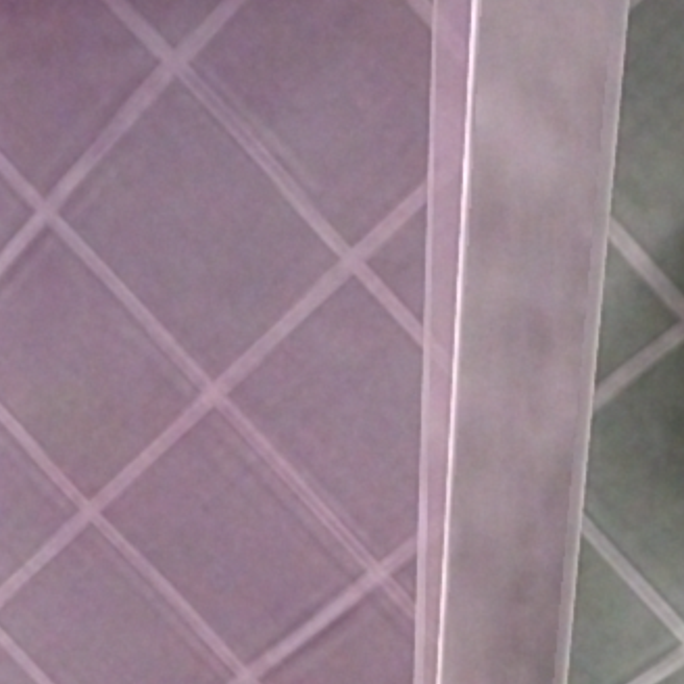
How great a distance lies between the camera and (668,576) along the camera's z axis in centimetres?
22.8

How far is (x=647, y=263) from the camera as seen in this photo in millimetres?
217

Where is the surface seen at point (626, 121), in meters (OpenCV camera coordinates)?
(0.046, -0.035, 0.213)

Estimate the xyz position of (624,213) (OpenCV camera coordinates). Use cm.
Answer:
(4.7, -2.1, 21.6)

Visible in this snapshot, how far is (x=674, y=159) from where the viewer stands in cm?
21.2

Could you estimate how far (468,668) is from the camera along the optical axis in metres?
0.049

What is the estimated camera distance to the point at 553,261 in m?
0.045

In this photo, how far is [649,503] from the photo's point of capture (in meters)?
0.226

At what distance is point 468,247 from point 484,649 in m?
0.016

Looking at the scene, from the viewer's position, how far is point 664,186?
21.3 cm

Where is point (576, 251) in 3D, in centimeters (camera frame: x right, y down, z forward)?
(0.8, -0.3, 4.5)

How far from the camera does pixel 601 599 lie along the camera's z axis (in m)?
0.233

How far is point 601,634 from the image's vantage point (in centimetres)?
23.4
